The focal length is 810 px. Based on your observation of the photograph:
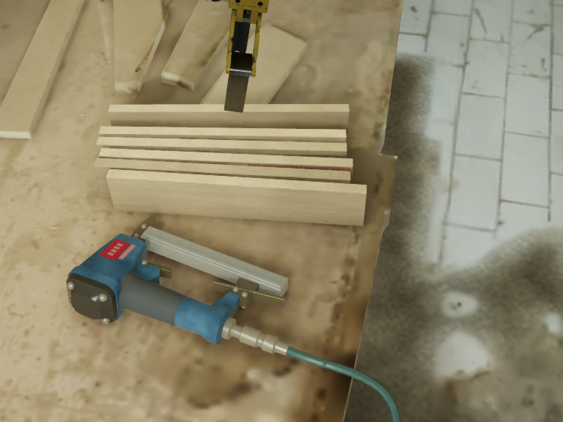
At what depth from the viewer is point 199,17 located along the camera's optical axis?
3.891 feet

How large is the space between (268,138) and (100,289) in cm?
27.5

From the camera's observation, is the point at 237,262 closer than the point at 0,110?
Yes

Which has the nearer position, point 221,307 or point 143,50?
point 221,307

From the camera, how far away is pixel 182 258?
0.896m

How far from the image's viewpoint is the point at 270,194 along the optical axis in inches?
36.00

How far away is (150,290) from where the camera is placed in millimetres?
834

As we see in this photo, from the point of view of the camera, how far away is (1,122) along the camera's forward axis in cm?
104.4

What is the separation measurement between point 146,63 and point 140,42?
0.048m

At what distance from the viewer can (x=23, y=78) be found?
1.100 meters

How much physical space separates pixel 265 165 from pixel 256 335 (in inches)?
8.44

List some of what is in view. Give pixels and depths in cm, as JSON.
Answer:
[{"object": "blue pneumatic nailer", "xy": [117, 267], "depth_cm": 84.6}, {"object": "long beige strip", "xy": [59, 13], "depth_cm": 119.6}, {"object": "teal air hose", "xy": [376, 387], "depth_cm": 79.8}, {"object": "short beige offcut", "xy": [207, 22], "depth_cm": 117.9}]

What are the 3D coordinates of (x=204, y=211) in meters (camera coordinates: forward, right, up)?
(0.948, -0.090, 0.000)

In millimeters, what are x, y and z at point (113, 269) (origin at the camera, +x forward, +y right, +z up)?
(843, -174, -60)

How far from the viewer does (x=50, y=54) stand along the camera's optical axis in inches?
44.63

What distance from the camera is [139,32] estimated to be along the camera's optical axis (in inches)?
45.81

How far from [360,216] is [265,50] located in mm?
329

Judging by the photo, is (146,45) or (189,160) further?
(146,45)
